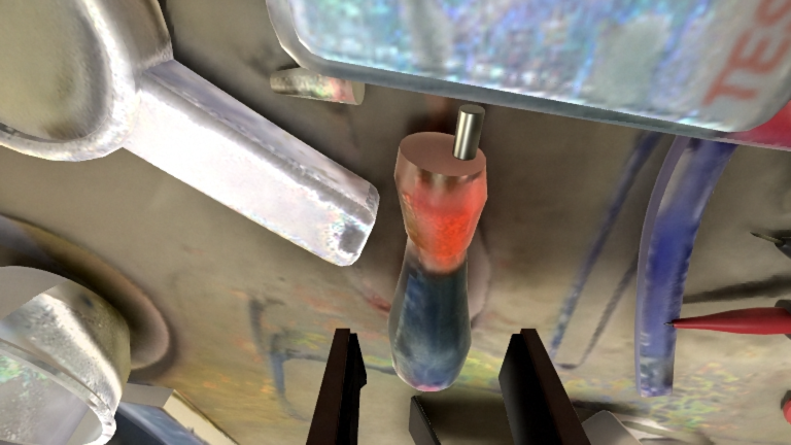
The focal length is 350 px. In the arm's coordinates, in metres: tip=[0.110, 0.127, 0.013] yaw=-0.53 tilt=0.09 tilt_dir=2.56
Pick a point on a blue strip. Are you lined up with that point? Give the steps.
Blue strip: pixel (706, 158)
Where the gripper would land: (433, 338)
Gap right in the image ≈ 0.072 m
Gap up in the image ≈ 0.059 m
Image right, in the arm's axes = (cos(yaw), sin(yaw)) = (cos(-0.53), sin(-0.53)) = (0.863, -0.506)
Image up, in the arm's axes = (-sin(yaw), cos(yaw)) = (0.506, 0.863)
Move = gap right × image right + gap up × image up = 0.072 × (0.863, -0.506) + 0.059 × (0.506, 0.863) = (0.092, 0.014) m
New position = tip + move = (0.110, 0.127) + (0.092, 0.014) = (0.202, 0.141) m
Distance to move = √(0.092² + 0.014²) = 0.093 m
Lined up (within 0.02 m)? 0.093 ≥ 0.02, so no
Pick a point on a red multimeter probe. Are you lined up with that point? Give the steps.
Red multimeter probe: pixel (769, 318)
Where the gripper would land: (433, 338)
Gap right in the image ≈ 0.117 m
Gap up in the image ≈ 0.002 m
Image right, in the arm's axes = (cos(yaw), sin(yaw)) = (cos(-0.53), sin(-0.53)) = (0.863, -0.506)
Image up, in the arm's axes = (-sin(yaw), cos(yaw)) = (0.506, 0.863)
Move = gap right × image right + gap up × image up = 0.117 × (0.863, -0.506) + 0.002 × (0.506, 0.863) = (0.102, -0.057) m
New position = tip + move = (0.110, 0.127) + (0.102, -0.057) = (0.212, 0.070) m
Distance to move = √(0.102² + (-0.057)²) = 0.117 m
Lined up (within 0.02 m)? 0.117 ≥ 0.02, so no
